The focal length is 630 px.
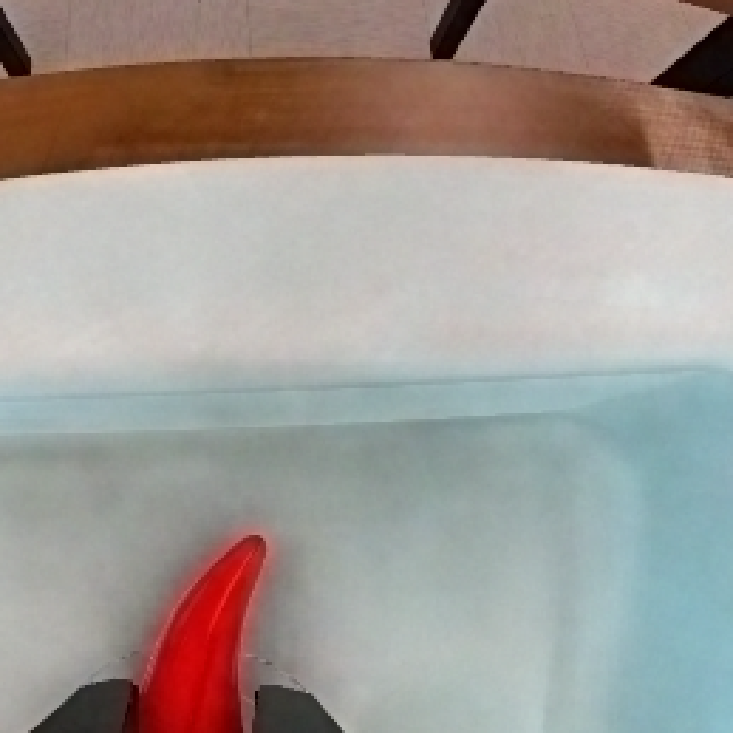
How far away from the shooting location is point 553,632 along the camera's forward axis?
0.433ft

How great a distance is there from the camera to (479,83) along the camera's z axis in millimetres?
178

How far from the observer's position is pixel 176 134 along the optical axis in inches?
6.27

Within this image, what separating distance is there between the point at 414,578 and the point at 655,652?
57 millimetres

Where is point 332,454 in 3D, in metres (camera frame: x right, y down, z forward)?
(-0.007, 0.017, 0.125)

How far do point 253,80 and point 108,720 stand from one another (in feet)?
0.526

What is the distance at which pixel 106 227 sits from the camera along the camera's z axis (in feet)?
0.209

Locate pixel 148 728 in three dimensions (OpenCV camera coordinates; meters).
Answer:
(-0.036, 0.064, 0.094)

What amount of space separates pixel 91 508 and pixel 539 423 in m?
0.093

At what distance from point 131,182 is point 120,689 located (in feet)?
0.283

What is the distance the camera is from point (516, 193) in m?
0.073

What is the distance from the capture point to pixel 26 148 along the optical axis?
0.495ft

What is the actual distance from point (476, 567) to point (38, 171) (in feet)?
0.492

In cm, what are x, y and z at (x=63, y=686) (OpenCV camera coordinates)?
(-6.1, 6.9, 11.1)

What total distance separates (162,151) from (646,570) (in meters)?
0.158

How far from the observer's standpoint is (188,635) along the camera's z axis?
0.100 meters

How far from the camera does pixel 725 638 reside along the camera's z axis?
0.325 feet

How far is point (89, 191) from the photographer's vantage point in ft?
0.209
